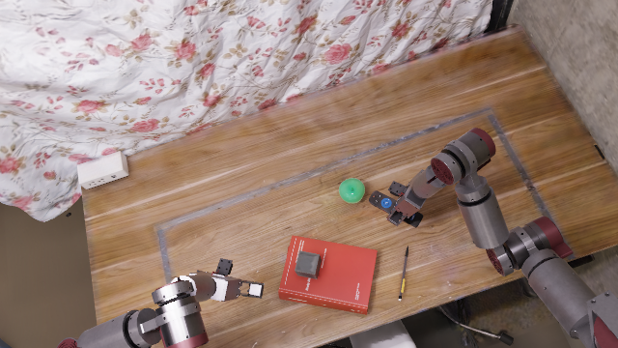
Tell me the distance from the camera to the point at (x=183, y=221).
Approx. 1.52 metres.
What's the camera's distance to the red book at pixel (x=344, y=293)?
Approx. 1.34 metres.
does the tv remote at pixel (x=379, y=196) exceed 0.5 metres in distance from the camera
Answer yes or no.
Yes.
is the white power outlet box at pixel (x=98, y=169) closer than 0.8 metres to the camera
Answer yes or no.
No.
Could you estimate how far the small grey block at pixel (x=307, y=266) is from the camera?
Approx. 1.33 metres.
